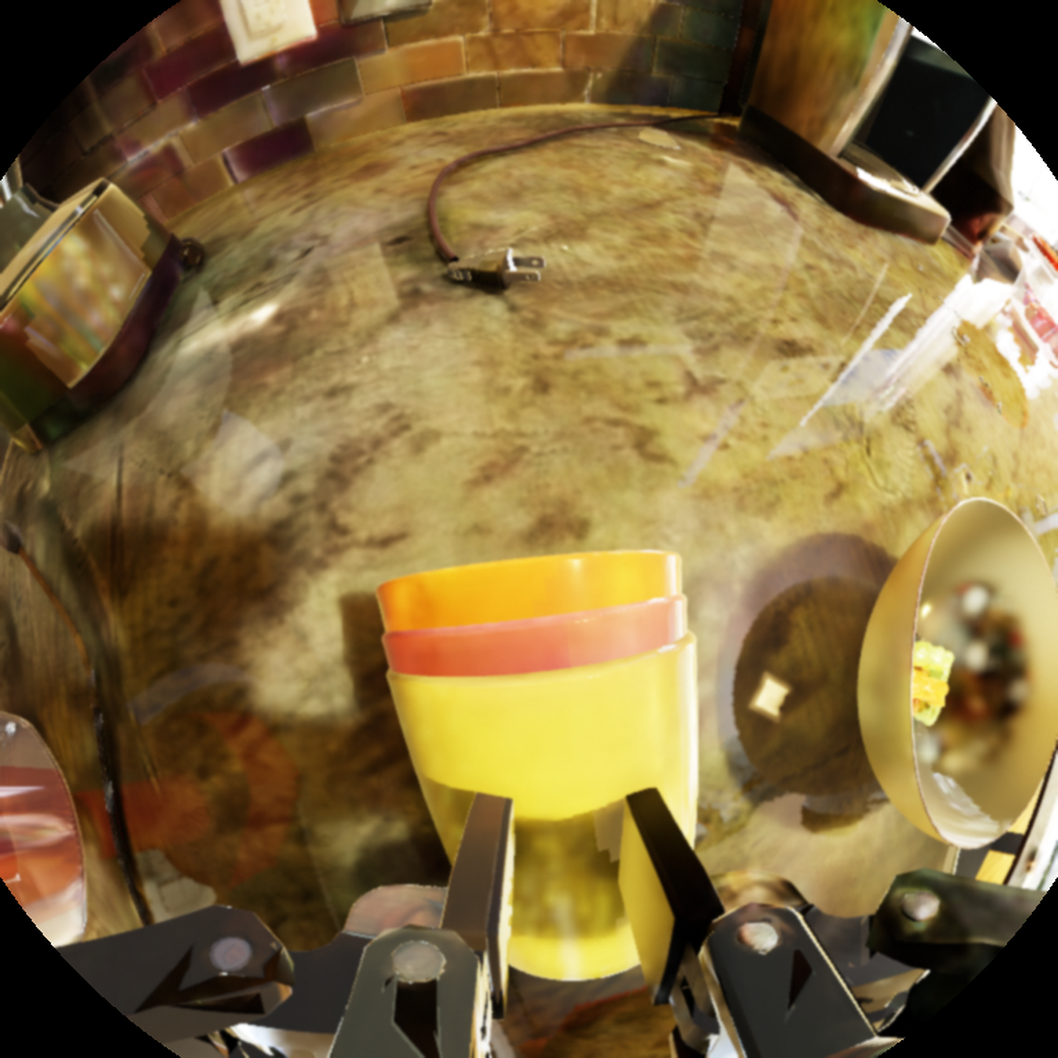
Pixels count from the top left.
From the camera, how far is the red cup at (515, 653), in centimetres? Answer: 6.9 cm.
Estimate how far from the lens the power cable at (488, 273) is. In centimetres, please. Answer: 18.7 cm.
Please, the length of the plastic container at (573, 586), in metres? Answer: 0.063 m.
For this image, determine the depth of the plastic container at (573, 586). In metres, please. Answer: 0.072 m.
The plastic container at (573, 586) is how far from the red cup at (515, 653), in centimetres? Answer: 1.5 cm.
